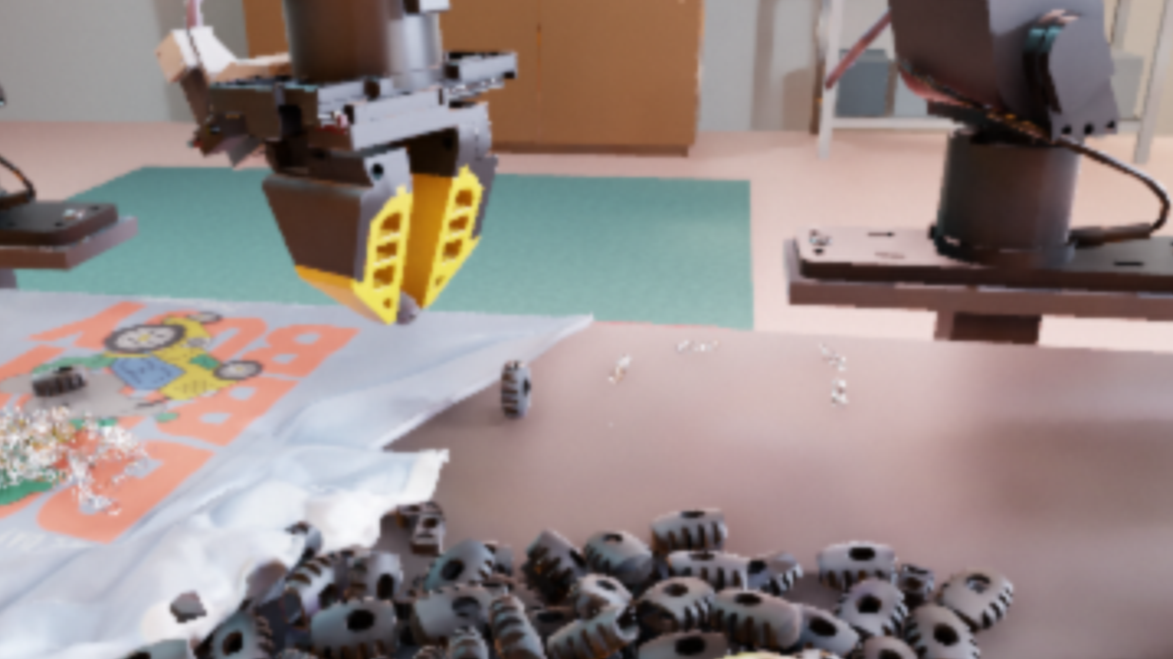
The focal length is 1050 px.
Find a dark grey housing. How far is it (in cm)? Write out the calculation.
Position in the image: (322, 591)
Edges: (282, 615), (346, 564)
Size in the image = sqrt((346 - 282)**2 + (615 - 564)**2) = 82 px
True size ~ 2.1 cm
Depth = focal length * true size / size in the image = 1050 * 2.1 / 82 = 26.9 cm
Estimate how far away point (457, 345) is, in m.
0.45
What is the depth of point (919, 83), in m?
0.52
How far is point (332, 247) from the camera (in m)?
0.39
